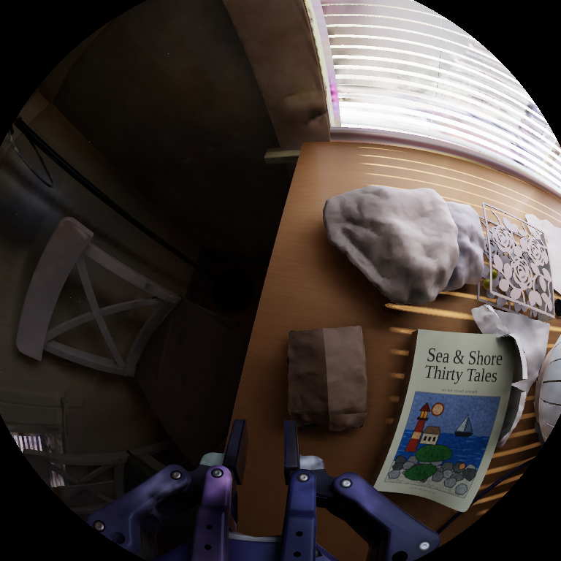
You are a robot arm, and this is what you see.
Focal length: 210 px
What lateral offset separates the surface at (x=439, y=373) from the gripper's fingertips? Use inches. Right: 7.0 in.
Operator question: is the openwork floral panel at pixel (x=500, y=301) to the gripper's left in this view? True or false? False.
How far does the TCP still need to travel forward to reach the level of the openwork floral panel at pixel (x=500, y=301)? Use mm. About 82 mm.
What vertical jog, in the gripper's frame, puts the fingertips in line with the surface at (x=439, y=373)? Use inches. Down: 0.5 in.
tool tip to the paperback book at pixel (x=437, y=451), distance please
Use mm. About 198 mm.
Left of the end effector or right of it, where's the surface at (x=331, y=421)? Right.
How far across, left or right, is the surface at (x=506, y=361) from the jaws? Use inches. Right: 9.6 in.
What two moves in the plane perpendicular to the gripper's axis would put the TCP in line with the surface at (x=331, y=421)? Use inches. Right: 2.4 in, down: 2.2 in.
